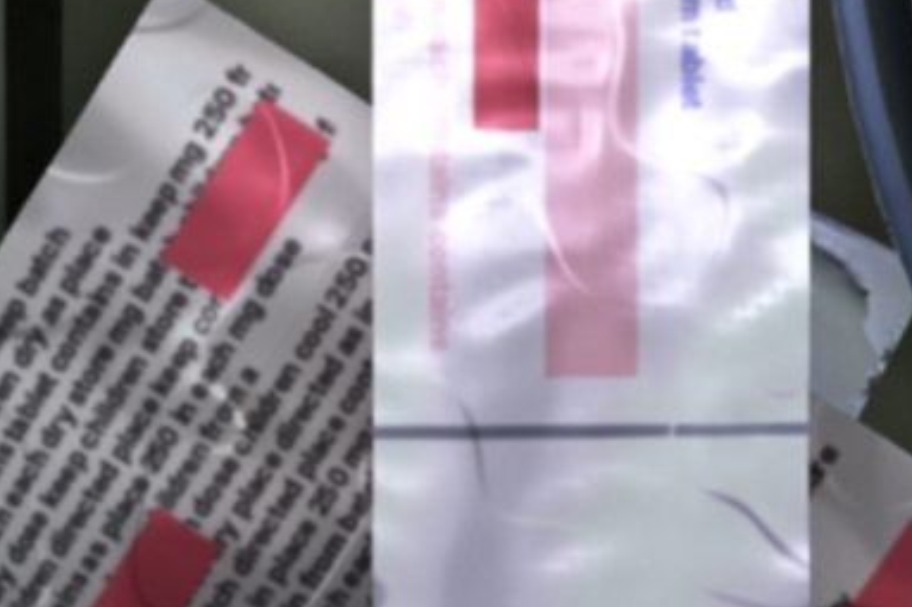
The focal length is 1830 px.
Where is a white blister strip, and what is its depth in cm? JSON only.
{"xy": [613, 539], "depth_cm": 17.6}
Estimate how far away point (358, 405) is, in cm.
18.3
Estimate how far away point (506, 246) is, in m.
0.175
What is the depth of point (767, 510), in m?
0.177
